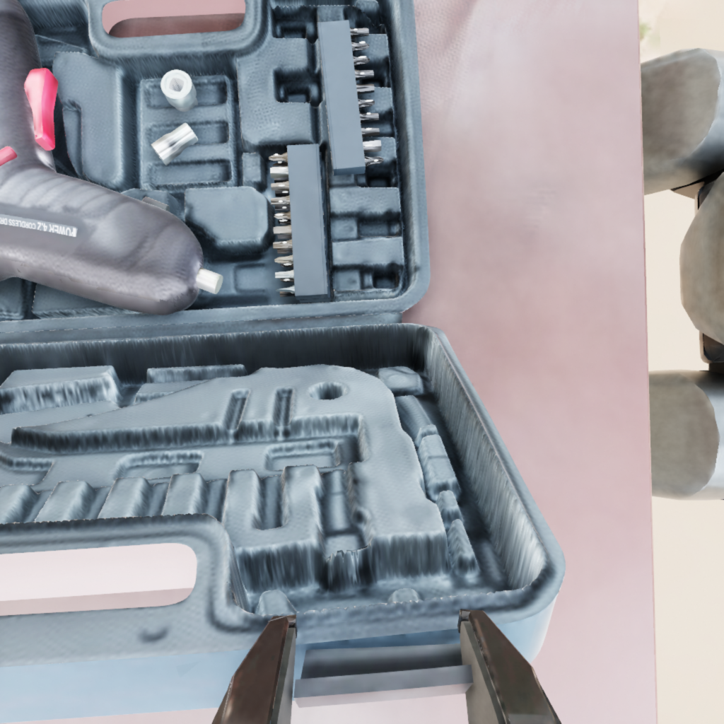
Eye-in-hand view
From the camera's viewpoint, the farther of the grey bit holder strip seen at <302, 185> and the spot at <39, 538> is the grey bit holder strip seen at <302, 185>.
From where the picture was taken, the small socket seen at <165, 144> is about 0.311m away.
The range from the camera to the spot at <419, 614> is 0.125m.
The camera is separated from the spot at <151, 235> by 0.280m.
